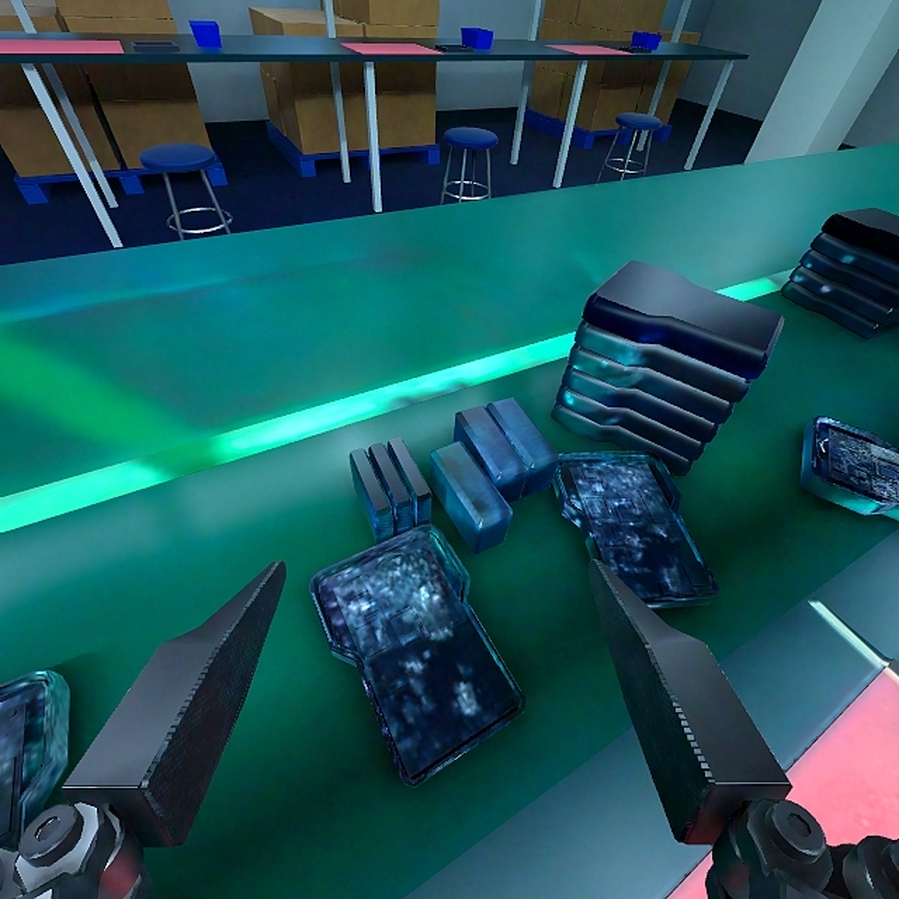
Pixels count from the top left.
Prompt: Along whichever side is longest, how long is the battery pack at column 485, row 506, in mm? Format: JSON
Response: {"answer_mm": 94}

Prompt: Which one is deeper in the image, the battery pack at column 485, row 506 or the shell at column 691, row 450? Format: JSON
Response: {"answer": "shell"}

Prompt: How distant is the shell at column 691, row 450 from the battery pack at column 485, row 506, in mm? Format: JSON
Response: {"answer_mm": 209}

